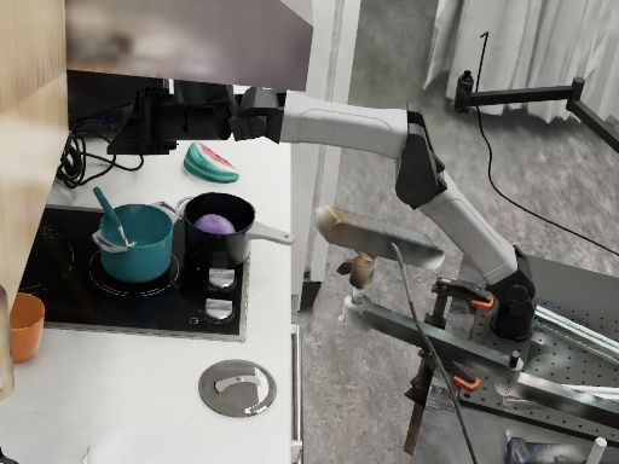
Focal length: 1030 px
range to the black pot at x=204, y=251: 5.4 ft.
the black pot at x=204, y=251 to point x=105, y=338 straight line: 0.7 ft.
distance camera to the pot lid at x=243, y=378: 4.8 ft.
